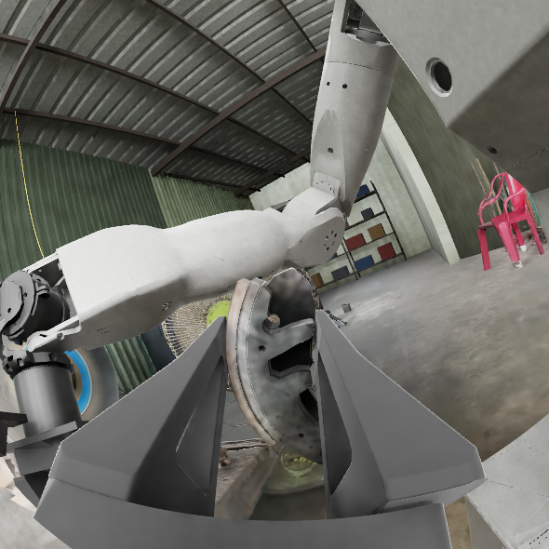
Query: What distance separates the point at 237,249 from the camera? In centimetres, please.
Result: 35 cm
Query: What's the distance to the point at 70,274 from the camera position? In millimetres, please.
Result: 241 mm
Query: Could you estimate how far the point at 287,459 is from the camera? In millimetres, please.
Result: 898 mm
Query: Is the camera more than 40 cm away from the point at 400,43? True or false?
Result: false
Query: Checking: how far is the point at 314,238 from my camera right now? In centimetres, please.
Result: 46 cm
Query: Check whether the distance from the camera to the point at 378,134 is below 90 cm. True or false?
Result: true
